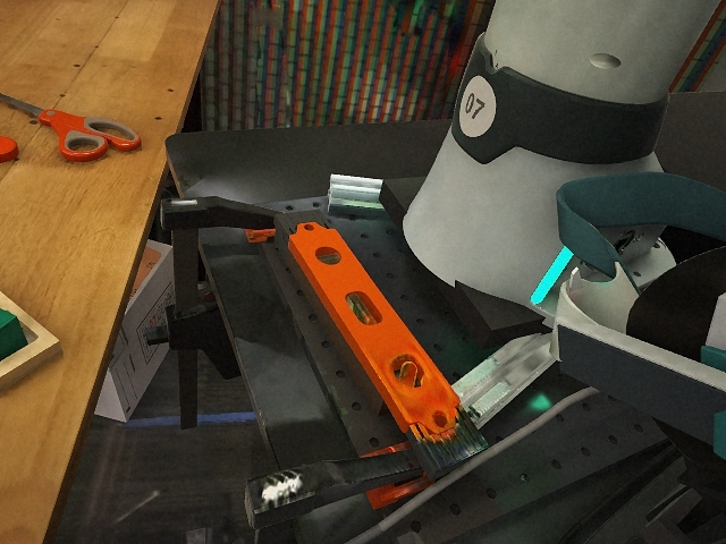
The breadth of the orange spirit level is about 4.6 cm.
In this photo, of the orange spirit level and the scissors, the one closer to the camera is the orange spirit level.
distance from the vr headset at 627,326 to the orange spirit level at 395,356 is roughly 13.8 cm
